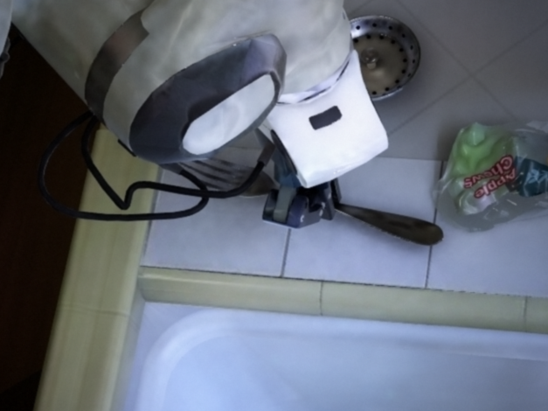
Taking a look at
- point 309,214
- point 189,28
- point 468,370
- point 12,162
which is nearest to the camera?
point 189,28

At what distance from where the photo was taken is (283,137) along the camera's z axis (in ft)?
4.195

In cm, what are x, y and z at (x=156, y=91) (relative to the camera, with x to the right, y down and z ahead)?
(-6.9, -6.7, 118.0)

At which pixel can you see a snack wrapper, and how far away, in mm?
(497, 169), 1478 mm

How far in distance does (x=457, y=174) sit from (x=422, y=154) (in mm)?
52

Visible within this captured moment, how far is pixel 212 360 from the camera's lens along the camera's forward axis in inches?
60.39

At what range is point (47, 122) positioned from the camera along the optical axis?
2701 mm

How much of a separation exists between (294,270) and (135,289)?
12.1 cm

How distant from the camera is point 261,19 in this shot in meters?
1.193

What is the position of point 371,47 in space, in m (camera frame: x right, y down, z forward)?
(0.075, -0.122, 1.544)

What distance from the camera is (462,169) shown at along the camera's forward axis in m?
1.482

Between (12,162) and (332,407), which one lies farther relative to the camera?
(12,162)

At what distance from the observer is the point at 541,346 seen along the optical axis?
1.460 meters

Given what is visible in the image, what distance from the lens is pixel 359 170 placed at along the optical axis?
1.526 metres

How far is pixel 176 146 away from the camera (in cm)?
120.1

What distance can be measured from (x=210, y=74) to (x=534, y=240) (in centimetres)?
38.5

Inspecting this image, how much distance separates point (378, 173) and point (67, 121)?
4.040 ft

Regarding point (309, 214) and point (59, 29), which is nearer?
point (59, 29)

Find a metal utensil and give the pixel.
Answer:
(395,227)
